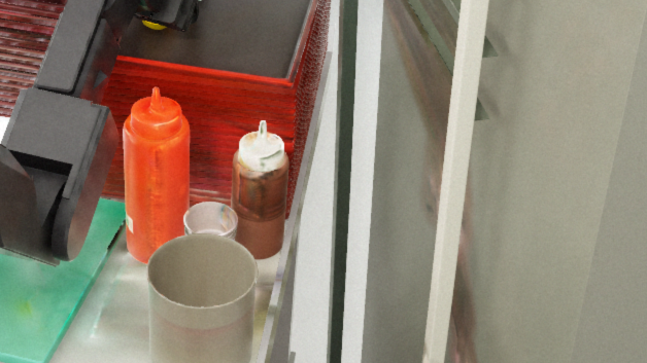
Q: which one is more distant the spot at pixel (x=1, y=94) or the grey canister at (x=184, y=291)
Use a full sentence.
A: Out of the spot at pixel (x=1, y=94) and the grey canister at (x=184, y=291), the one further from the camera is the spot at pixel (x=1, y=94).
Q: which one is more distant the spot at pixel (x=83, y=114) or the spot at pixel (x=150, y=85)
Use a full sentence.
A: Out of the spot at pixel (x=83, y=114) and the spot at pixel (x=150, y=85), the one further from the camera is the spot at pixel (x=150, y=85).
Q: which one is more distant the spot at pixel (x=41, y=112) or the spot at pixel (x=312, y=2)
Use a full sentence.
A: Out of the spot at pixel (x=41, y=112) and the spot at pixel (x=312, y=2), the one further from the camera is the spot at pixel (x=312, y=2).
Q: Range to the brown sauce bottle at (x=253, y=201) (meters)? Use a full sentence.
A: The brown sauce bottle at (x=253, y=201) is at a depth of 1.51 meters.
Q: Quick one: depth of the spot at pixel (x=82, y=250) (meters)? Use a full sentence.
A: The spot at pixel (x=82, y=250) lies at roughly 1.54 meters from the camera.
Q: how far is it the spot at pixel (x=41, y=112) to the grey canister at (x=184, y=291)
Give it in meters. Use a full sentence.
A: A straight line from the spot at pixel (x=41, y=112) to the grey canister at (x=184, y=291) would be 0.28 meters long.
Q: Checking: how far is the spot at pixel (x=245, y=68) from my camera right now (meters)? Use a full sentence.
A: By my estimate, the spot at pixel (x=245, y=68) is 1.53 meters from the camera.
Q: I'd like to know the distance between the brown sauce bottle at (x=253, y=201) and the spot at pixel (x=150, y=85). Give it in meters. Use a full sentence.
A: The straight-line distance between the brown sauce bottle at (x=253, y=201) and the spot at pixel (x=150, y=85) is 0.19 meters.
